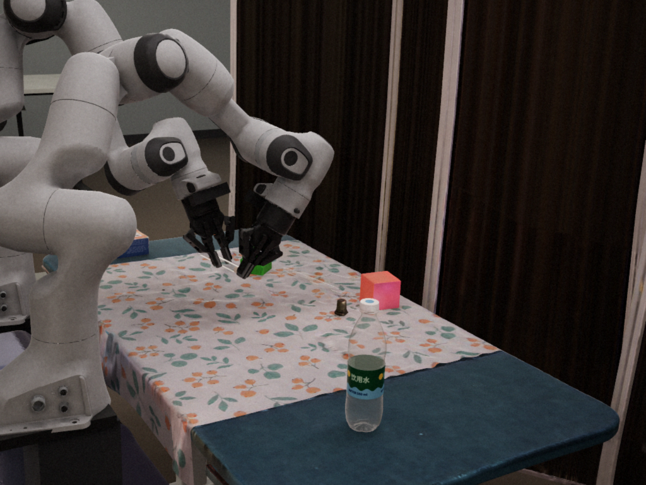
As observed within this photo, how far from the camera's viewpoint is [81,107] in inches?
56.70

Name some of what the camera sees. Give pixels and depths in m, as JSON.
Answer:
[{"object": "clear water bottle", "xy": [370, 332], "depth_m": 1.445}, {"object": "orange red cube", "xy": [372, 288], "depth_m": 2.035}]

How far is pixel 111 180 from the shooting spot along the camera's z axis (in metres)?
1.934

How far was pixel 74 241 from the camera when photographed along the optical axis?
1.385 m

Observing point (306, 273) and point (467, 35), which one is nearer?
point (467, 35)

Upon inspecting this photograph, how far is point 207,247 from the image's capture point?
78.14 inches

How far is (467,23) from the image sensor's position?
210.5 cm

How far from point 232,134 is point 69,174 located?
0.497 meters

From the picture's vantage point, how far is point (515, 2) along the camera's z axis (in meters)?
2.059

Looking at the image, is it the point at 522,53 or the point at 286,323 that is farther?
the point at 522,53

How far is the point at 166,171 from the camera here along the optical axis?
1880 millimetres

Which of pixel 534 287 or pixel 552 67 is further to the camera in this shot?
pixel 534 287

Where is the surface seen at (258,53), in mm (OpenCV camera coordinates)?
(-189, -551, 2562)

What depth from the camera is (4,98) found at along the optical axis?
179.6 cm

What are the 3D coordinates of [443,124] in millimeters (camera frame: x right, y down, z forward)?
(304, -296, 2204)

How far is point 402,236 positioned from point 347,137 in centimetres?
35.6

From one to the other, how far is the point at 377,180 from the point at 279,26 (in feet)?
1.834

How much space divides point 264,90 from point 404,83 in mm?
413
